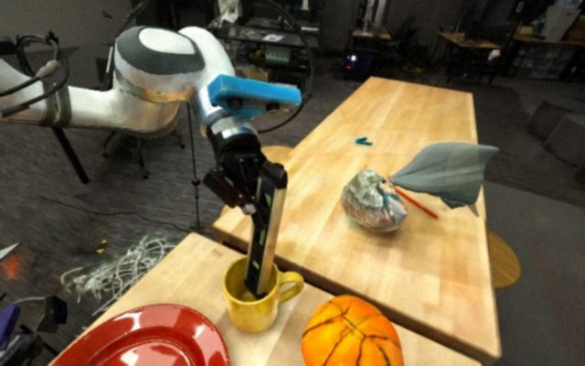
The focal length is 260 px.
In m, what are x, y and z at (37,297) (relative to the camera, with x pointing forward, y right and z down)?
(1.413, -1.370, 0.615)

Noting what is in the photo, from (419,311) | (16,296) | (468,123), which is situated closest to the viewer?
(419,311)

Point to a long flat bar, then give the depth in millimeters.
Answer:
[271, 187], 343 millimeters

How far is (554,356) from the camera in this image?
1.315 m

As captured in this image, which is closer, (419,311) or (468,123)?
(419,311)

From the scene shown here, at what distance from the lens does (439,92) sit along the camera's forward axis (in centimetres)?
150.9

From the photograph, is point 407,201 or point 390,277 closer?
point 390,277

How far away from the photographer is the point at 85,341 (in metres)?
0.394

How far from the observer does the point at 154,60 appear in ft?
1.132

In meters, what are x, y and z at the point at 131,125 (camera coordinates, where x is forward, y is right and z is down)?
(0.426, -0.261, -0.092)

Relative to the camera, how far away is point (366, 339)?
331 millimetres

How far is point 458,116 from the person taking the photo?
1.234 meters

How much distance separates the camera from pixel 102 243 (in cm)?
170.5

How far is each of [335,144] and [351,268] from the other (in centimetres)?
53.2

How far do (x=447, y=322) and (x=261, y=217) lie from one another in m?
0.386

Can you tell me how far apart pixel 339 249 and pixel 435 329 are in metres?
0.220

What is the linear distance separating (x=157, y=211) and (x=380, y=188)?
1.831 metres

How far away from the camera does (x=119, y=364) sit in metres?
0.389
